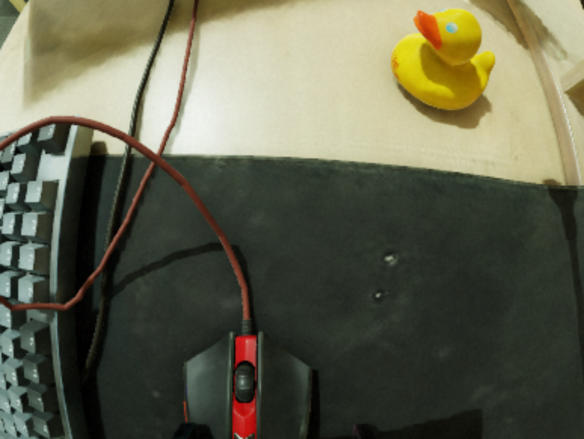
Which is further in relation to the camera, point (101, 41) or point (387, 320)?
point (101, 41)

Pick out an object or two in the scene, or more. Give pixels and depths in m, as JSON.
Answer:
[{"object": "yellow rubber duck", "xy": [451, 58], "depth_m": 0.150}, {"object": "red mouse cable", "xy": [116, 239], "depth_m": 0.160}]

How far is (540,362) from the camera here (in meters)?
0.157

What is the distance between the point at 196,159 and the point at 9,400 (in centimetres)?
21.2

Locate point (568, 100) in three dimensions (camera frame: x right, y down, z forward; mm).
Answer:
(254, -109, 183)

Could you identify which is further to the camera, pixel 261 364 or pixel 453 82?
pixel 453 82

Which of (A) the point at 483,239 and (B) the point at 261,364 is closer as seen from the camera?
(B) the point at 261,364

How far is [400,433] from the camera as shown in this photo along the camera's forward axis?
153 mm

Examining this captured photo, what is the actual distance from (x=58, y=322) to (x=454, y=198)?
25.3cm

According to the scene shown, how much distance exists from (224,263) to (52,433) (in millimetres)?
158

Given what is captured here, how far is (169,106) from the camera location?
0.603 feet

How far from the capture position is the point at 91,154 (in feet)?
0.569

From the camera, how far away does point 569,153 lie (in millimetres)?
182

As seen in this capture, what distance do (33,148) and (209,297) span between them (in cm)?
14.8

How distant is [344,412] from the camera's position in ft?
0.509

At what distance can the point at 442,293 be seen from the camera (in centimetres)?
16.8

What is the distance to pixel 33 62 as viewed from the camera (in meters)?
0.189

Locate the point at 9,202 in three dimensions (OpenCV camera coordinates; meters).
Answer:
(-0.172, -0.010, 0.130)
